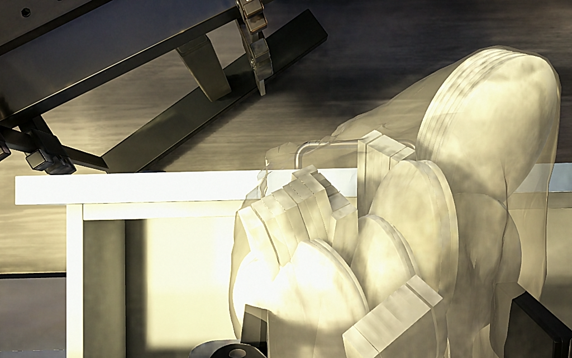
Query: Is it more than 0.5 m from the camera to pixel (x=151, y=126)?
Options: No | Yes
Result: Yes
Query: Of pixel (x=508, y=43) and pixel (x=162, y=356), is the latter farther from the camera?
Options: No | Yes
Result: No
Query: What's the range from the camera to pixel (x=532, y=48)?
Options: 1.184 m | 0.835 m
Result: 1.184 m
